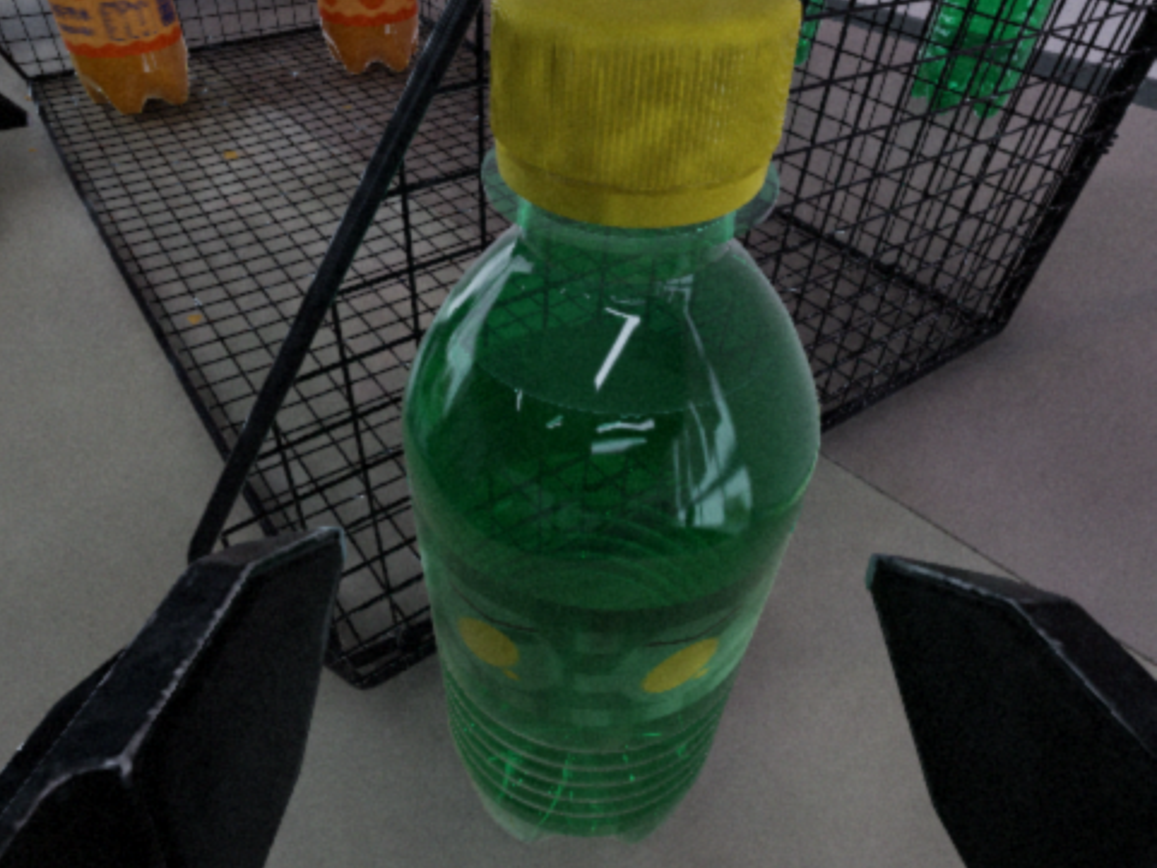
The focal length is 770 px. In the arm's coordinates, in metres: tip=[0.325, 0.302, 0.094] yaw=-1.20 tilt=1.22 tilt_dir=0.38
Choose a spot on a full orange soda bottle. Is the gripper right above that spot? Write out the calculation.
Full orange soda bottle: pixel (126, 54)
Spot straight below the gripper: (580, 791)
Error right in the picture ≈ -0.247 m
Error up in the picture ≈ 0.369 m
Picture right, in the arm's axes = (cos(yaw), sin(yaw)) = (cos(-1.20), sin(-1.20)) = (0.362, -0.932)
Picture up, in the arm's axes = (-sin(yaw), cos(yaw)) = (0.932, 0.362)
Move = error right × picture right + error up × picture up = -0.247 × (0.362, -0.932) + 0.369 × (0.932, 0.362) = (0.254, 0.364) m
New position = tip + move = (0.325, 0.302) + (0.254, 0.364) = (0.579, 0.666) m
Distance to move = √(0.254² + 0.364²) = 0.444 m
Lined up (within 0.02 m)? 0.444 ≥ 0.02, so no
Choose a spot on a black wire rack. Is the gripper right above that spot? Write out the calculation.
Black wire rack: pixel (265, 412)
Spot straight below the gripper: (580, 791)
Error right in the picture ≈ -0.052 m
Error up in the picture ≈ 0.020 m
Picture right, in the arm's axes = (cos(yaw), sin(yaw)) = (cos(-1.20), sin(-1.20)) = (0.362, -0.932)
Picture up, in the arm's axes = (-sin(yaw), cos(yaw)) = (0.932, 0.362)
Move = error right × picture right + error up × picture up = -0.052 × (0.362, -0.932) + 0.020 × (0.932, 0.362) = (0.000, 0.056) m
New position = tip + move = (0.325, 0.302) + (0.000, 0.056) = (0.325, 0.358) m
Distance to move = √(0.000² + 0.056²) = 0.056 m
Lined up (within 0.02 m)? 0.056 ≥ 0.02, so no
